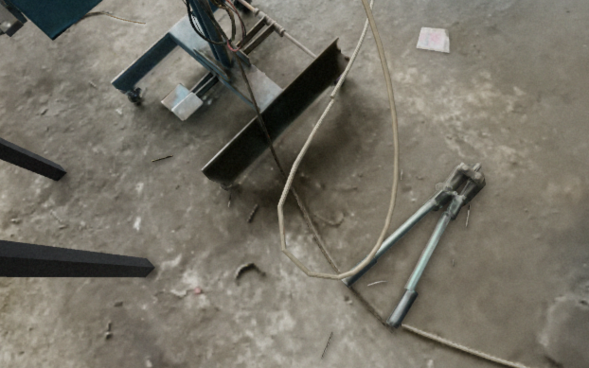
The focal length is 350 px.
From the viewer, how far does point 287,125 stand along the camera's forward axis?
1106 millimetres

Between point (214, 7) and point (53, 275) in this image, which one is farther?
point (214, 7)

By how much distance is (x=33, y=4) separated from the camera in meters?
0.45

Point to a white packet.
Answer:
[438,41]

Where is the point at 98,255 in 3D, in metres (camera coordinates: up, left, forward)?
(-0.171, 0.467, 0.822)

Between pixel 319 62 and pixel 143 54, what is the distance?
22.12 inches

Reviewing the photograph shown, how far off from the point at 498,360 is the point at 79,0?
4.129ft

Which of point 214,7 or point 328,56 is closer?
point 328,56

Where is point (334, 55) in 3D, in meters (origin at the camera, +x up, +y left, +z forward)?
(0.410, -0.128, 1.106)

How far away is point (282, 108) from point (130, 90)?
0.53 m

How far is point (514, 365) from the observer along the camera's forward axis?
0.97m

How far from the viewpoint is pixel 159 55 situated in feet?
3.81

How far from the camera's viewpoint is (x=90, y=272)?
791 mm

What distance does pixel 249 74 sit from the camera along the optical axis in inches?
42.02

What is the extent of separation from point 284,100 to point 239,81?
0.493 feet

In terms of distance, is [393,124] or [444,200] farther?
[444,200]

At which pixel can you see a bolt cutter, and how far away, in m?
[437, 202], 1.095 m

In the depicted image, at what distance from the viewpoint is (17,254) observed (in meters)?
0.57

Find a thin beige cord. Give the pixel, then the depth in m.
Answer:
[287, 254], 0.374 m

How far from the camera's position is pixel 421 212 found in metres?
1.08
